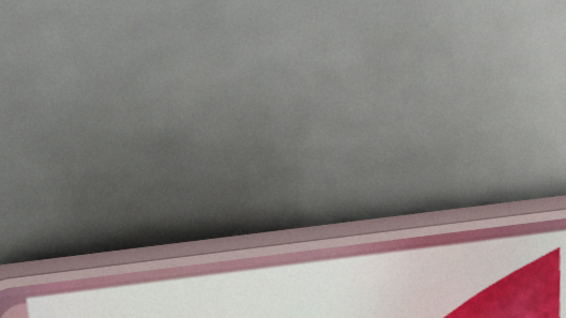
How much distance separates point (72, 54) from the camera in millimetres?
131

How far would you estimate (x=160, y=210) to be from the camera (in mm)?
138

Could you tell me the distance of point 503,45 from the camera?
0.442 ft

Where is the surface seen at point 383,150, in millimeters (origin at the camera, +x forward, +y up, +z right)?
(138, 1, 12)

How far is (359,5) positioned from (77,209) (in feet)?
0.135

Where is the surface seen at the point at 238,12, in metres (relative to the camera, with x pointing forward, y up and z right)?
(0.131, 0.017, -0.005)

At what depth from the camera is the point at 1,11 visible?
128 millimetres

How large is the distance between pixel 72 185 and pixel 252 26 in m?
0.029

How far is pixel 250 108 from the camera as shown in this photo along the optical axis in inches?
5.30

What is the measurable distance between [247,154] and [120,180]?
1.5 cm

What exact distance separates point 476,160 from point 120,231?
0.145 feet

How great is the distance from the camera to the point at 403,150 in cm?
13.8

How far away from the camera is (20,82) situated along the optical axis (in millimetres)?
131

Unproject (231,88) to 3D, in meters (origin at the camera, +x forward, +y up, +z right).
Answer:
(0.134, 0.008, -0.006)

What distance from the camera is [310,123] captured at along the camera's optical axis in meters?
0.136

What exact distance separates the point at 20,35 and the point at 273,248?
1.47 inches

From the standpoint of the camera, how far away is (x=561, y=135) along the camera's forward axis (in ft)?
0.456
